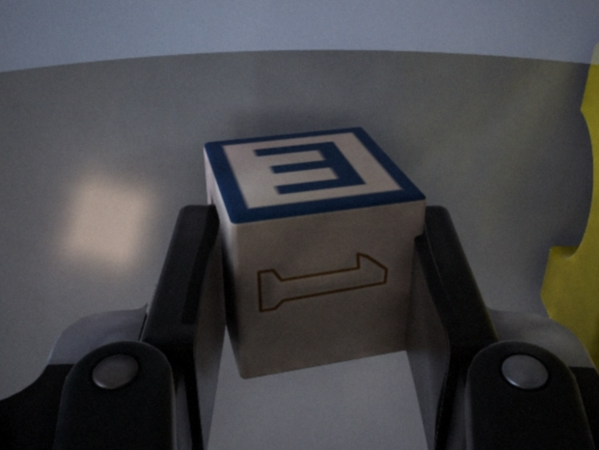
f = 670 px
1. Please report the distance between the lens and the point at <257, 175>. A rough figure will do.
Approximately 0.11 m
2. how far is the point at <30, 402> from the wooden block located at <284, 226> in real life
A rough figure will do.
Approximately 0.04 m
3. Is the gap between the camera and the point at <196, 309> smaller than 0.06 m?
No
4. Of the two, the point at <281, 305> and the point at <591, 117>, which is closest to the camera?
The point at <281, 305>
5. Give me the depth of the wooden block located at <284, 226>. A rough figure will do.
Approximately 0.10 m
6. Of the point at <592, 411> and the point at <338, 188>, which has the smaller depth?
The point at <592, 411>
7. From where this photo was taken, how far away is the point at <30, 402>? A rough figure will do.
Approximately 0.08 m
